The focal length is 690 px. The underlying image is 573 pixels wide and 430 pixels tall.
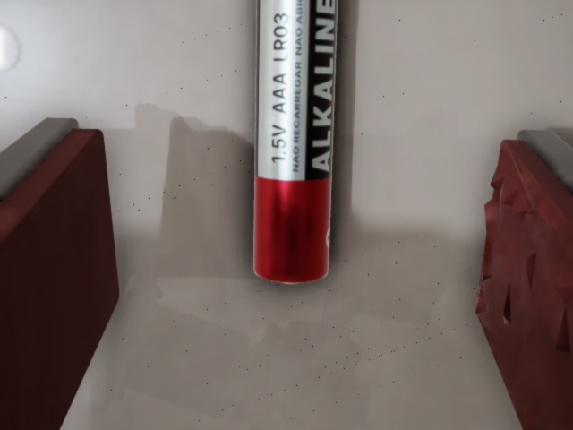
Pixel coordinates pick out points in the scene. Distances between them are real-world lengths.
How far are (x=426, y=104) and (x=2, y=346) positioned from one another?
65 millimetres

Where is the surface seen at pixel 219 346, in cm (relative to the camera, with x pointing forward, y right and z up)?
(10.1, -1.0, -1.9)

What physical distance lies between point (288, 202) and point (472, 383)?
0.04 meters

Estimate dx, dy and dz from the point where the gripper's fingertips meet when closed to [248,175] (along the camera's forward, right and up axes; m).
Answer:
(0.019, -0.006, 0.006)

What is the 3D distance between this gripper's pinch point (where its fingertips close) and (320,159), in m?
0.01

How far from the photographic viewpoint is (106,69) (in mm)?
94

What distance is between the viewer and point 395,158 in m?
0.10

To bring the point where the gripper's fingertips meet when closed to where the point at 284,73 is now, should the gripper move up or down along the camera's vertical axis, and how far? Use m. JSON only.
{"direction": "up", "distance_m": 0.018}

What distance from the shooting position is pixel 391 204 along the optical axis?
97 millimetres

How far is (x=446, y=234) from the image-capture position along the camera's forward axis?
9.7 cm

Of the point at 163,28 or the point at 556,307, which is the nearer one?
the point at 556,307

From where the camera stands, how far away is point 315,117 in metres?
0.09

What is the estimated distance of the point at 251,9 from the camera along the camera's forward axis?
92 millimetres

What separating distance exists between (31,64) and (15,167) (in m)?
0.04

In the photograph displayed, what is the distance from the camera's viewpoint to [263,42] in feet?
0.28

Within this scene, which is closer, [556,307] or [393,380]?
[556,307]

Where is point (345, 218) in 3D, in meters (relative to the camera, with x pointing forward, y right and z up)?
(0.097, 0.008, 0.000)

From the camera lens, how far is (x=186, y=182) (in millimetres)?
97

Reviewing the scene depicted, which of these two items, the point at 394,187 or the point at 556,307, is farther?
the point at 394,187

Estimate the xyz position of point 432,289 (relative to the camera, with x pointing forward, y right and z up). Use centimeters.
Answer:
(9.9, 2.1, -1.1)

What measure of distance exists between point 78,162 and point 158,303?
0.130ft

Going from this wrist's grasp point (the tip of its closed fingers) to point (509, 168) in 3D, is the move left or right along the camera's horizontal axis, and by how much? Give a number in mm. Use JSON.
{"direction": "right", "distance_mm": 21}

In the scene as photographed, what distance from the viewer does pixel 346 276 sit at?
3.89 inches

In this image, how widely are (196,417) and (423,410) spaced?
0.112ft
